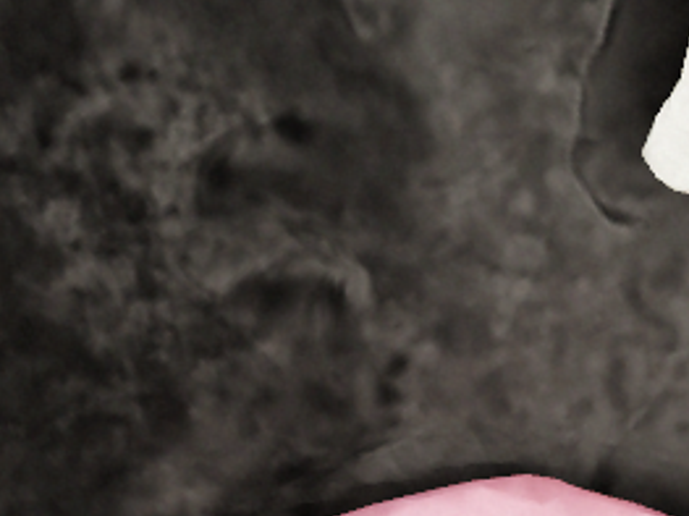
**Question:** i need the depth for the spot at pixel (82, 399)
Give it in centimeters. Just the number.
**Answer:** 39

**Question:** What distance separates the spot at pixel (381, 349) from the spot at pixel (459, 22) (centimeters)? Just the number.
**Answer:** 6

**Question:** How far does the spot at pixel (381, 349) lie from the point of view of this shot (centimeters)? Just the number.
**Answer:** 40

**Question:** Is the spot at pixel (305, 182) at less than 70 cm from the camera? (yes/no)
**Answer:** Yes

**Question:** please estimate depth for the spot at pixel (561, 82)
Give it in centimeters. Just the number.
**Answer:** 38

